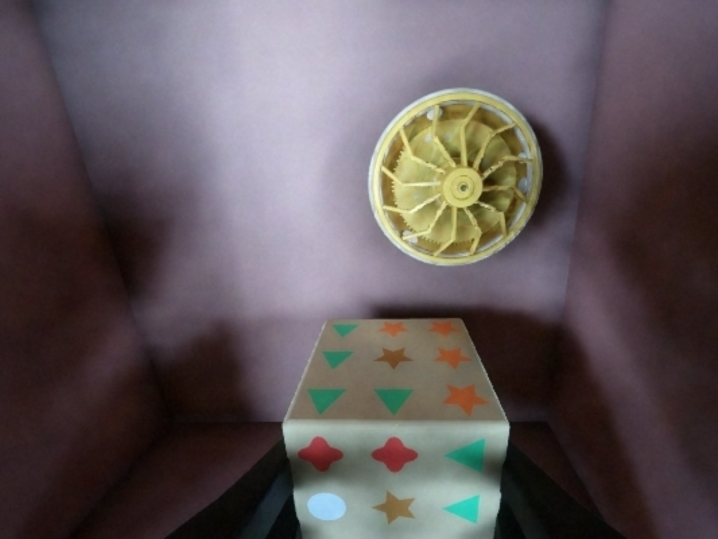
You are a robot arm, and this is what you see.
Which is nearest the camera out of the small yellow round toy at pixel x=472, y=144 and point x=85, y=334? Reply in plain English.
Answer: It looks like the small yellow round toy at pixel x=472, y=144 is nearer.
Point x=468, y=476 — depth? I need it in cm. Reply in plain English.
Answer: Its depth is about 7.0 centimetres.
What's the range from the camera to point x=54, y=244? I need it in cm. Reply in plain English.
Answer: 11.7 centimetres or so.
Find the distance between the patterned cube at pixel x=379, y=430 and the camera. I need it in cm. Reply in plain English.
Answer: 6.8 centimetres or so.
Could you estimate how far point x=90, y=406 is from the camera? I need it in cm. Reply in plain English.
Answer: 12.7 centimetres.
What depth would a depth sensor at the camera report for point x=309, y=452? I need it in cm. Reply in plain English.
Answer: It's roughly 7.1 centimetres from the lens.
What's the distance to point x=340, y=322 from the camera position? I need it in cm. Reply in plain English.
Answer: Looks like 11.2 centimetres.
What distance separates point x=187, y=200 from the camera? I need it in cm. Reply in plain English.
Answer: Roughly 12.8 centimetres.
